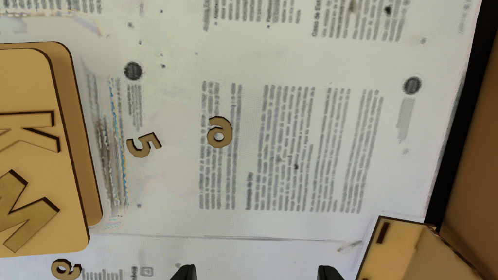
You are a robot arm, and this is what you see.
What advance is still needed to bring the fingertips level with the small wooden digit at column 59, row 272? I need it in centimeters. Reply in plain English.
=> Something like 9.2 centimetres.
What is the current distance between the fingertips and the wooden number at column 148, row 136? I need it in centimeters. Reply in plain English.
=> 11.5 centimetres away.
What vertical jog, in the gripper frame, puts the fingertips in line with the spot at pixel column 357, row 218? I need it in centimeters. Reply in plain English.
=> For the arm to point straight at the spot at pixel column 357, row 218, its up/down shift in the tool frame is 5.9 centimetres down.
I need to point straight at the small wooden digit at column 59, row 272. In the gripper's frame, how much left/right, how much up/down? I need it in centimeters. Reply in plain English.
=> The gripper should go 11.4 centimetres to the left and 8.9 centimetres down.
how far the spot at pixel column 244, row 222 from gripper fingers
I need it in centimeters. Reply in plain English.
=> The gap is 11.9 centimetres.
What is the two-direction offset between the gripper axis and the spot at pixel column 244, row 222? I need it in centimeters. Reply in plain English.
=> To line the gripper up with the spot at pixel column 244, row 222 in its own frame, it should move 0.6 centimetres to the left and 6.0 centimetres down.
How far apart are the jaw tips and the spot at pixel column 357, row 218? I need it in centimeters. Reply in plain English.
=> Distance is 13.5 centimetres.
